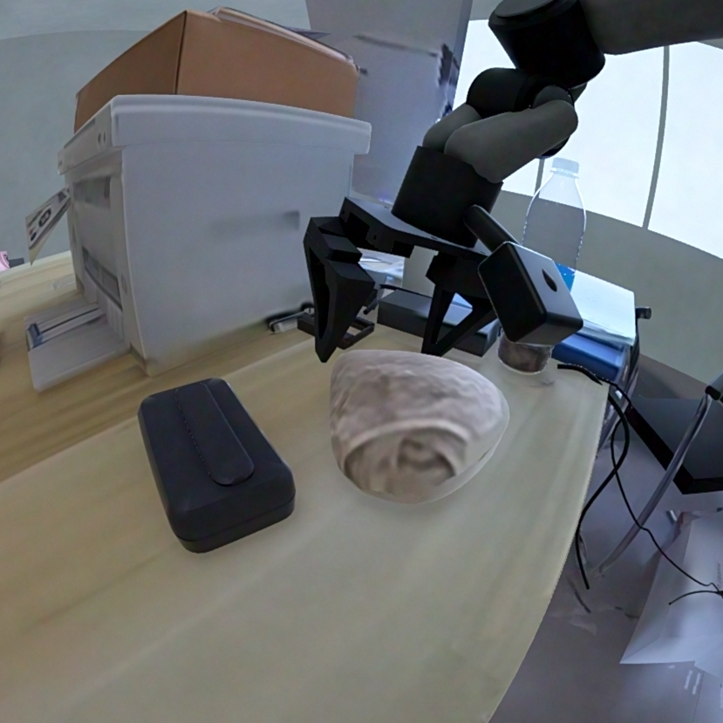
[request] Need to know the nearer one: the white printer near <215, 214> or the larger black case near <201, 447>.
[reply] It's the larger black case.
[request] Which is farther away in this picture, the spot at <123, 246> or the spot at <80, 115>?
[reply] Probably the spot at <80, 115>.
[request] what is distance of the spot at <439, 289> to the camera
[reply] Roughly 278 mm from the viewpoint.
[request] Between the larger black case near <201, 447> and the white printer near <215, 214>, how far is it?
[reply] My estimate is 212 mm.
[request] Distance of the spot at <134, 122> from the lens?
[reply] It's roughly 196 mm from the lens.
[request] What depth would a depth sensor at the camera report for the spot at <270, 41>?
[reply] I'd estimate 259 mm.
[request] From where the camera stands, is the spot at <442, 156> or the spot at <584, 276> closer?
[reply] the spot at <442, 156>
